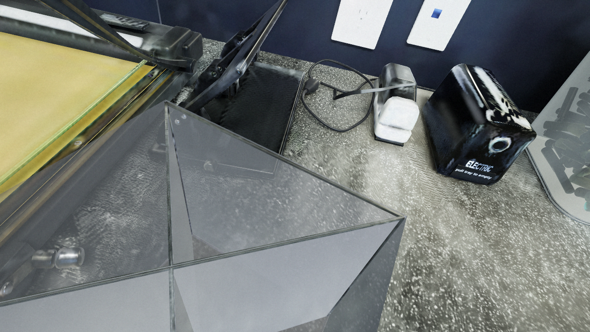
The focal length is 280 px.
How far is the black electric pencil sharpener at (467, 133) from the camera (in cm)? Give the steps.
Real size ≈ 14.2 cm
Edge pixels: (436, 170), (505, 89)
Size in pixels = sqrt((505 - 436)^2 + (170 - 89)^2) = 106 px
Depth = focal length * real size / size in pixels = 280 * 14.2 / 106 = 37.5 cm
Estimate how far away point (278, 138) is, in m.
0.371
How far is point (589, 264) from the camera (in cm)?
33.2
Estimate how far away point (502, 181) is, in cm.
41.3
